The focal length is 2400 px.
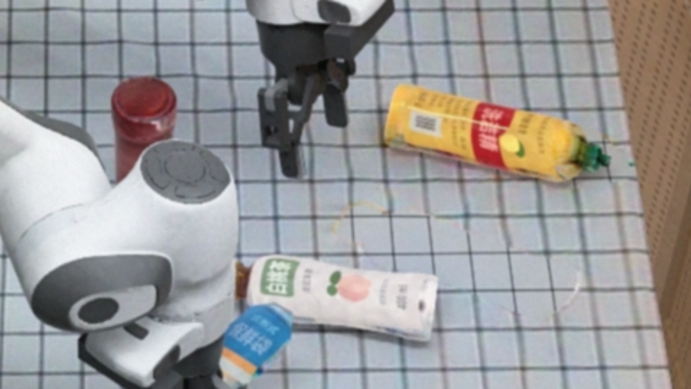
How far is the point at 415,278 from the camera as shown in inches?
90.11

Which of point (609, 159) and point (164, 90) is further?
point (609, 159)

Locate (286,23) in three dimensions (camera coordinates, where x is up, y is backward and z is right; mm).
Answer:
(152, -2139, -52)

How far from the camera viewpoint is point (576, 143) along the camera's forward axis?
2.423 metres

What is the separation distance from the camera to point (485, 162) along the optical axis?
2.443 m

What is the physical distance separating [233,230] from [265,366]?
288 mm

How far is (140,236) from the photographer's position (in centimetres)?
183.3

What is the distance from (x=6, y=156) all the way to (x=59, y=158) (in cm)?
4.2

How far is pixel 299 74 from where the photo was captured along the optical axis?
2185 millimetres

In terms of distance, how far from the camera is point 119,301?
1.845 meters

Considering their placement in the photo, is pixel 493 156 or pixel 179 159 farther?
pixel 493 156

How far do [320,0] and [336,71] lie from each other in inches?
5.25

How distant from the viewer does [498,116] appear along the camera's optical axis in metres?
2.431

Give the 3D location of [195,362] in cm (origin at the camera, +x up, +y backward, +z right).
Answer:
(-13.8, -197.5, -12.3)

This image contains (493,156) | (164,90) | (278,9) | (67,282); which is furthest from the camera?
(493,156)

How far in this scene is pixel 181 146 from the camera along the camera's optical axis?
1.860 metres

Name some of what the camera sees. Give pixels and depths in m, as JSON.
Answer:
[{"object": "yellow cylindrical container", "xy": [551, 152], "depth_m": 2.419}, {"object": "white bottle", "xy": [295, 284], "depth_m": 2.279}]
